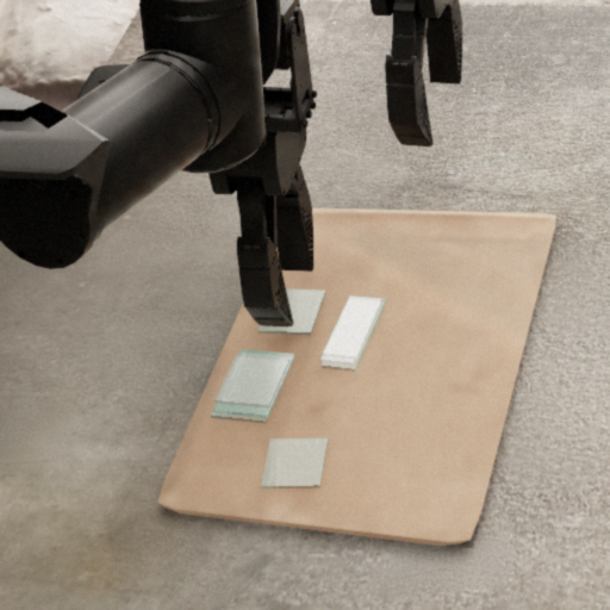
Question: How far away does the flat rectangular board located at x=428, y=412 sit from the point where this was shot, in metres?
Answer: 1.47 m

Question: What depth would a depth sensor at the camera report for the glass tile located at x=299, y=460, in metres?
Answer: 1.44 m

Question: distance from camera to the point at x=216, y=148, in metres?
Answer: 1.30 m

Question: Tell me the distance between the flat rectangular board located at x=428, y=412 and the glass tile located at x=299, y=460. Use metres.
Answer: 0.11 m

